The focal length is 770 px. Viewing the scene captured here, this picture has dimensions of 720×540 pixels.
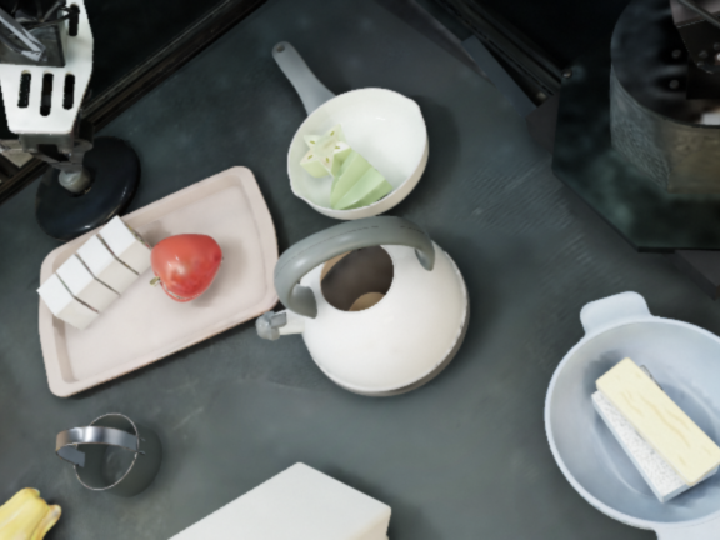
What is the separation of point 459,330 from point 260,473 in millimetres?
176

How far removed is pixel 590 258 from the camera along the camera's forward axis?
1.775ft

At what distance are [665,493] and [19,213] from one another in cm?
62.9

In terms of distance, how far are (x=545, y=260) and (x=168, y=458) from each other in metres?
0.32

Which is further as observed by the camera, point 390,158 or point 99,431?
point 390,158

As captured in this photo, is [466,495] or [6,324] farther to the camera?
[6,324]

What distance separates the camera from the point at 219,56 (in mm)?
758

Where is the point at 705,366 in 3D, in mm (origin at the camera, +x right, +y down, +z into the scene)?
(208, 58, 464)

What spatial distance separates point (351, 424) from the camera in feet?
1.79

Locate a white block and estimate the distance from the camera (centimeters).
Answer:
[70,310], 63.5 centimeters

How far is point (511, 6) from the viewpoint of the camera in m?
0.67

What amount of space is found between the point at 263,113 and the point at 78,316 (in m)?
0.24

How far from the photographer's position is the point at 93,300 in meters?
0.65

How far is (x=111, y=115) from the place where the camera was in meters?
0.77

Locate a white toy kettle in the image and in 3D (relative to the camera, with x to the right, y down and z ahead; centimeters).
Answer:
(396, 331), at (2.4, 4.0, 50.1)

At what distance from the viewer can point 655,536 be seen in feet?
1.49

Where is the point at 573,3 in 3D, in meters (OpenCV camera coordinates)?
(0.179, -0.224, 0.645)

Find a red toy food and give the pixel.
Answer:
[193, 263]

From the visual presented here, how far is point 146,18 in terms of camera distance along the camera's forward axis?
0.74 metres

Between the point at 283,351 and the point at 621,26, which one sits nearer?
the point at 621,26
